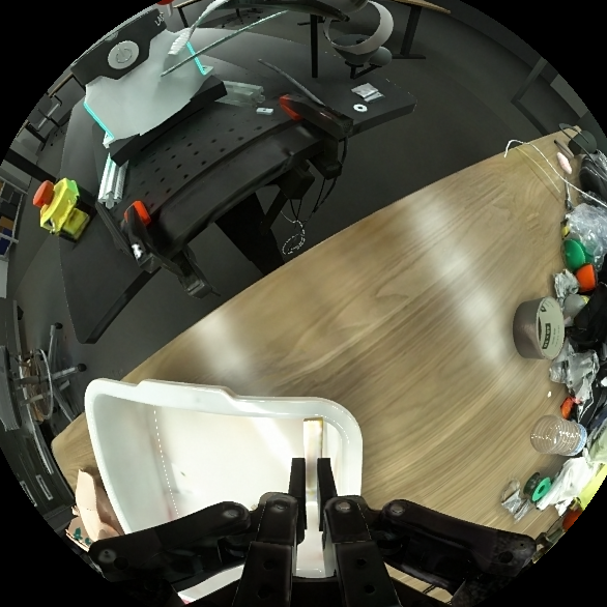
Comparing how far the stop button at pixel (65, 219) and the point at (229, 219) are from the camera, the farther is the point at (229, 219).
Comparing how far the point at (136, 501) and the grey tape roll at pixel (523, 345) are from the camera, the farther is the grey tape roll at pixel (523, 345).
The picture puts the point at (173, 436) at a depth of 232 mm.
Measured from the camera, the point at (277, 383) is 240 mm away.
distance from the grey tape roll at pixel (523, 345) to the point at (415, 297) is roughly 176 mm
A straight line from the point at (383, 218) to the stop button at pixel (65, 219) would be 440 mm long.
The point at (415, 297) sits 245 mm from the camera.
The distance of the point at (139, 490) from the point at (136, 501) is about 17 mm.
